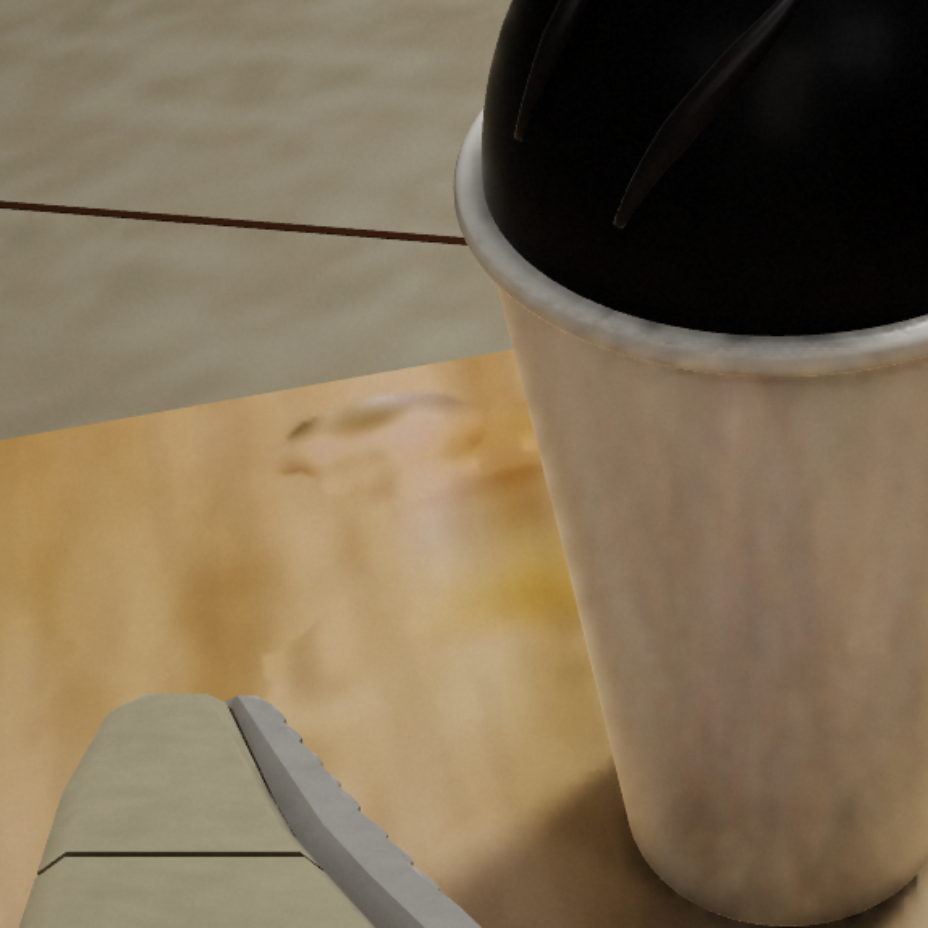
What is the separation between the fingertips and the white cup at column 849, row 613? Give it in mm. Answer in a sentence. -> The separation between the fingertips and the white cup at column 849, row 613 measures 68 mm.
Hey, is point column 786, row 154 within 91 mm of your fingertips right now? Return a boolean. -> True
What distance lies between point column 699, row 797 and the tips of the gripper? Give it in mm. Answer in a sentence. -> The straight-line distance between the gripper tips and point column 699, row 797 is 109 mm.
